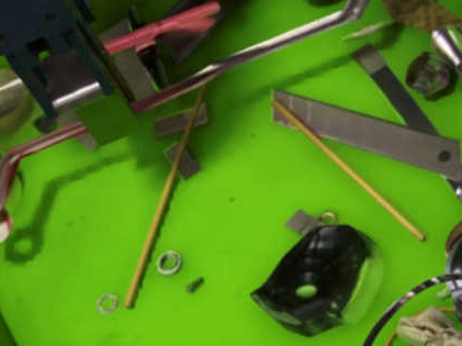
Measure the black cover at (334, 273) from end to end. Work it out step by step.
Actual span ≈ 5.5 cm
Endpoints: (285, 329), (368, 236)
Apparent span = √((368 - 285)² + (329 - 236)²) = 125 px
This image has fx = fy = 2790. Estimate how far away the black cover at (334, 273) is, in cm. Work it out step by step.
Distance = focal length × actual span / apparent span = 2790 × 5.5 / 125 = 122.8 cm
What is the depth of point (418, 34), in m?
1.275
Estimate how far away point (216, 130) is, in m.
1.290
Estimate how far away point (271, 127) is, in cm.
127.8
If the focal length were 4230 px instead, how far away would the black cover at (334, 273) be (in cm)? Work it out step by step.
Distance = focal length × actual span / apparent span = 4230 × 5.5 / 125 = 186.1 cm
